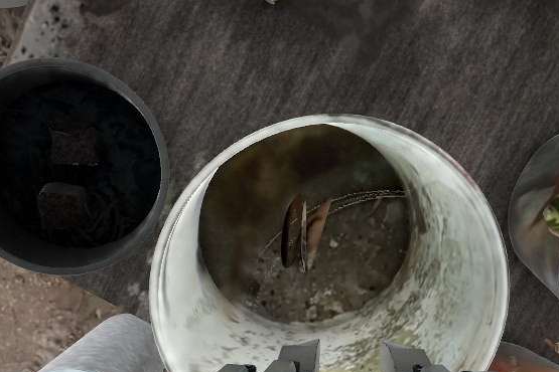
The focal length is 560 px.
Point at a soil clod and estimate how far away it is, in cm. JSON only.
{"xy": [52, 199], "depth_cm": 39.9}
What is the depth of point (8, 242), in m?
0.39
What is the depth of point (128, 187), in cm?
41.6
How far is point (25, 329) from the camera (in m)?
1.20
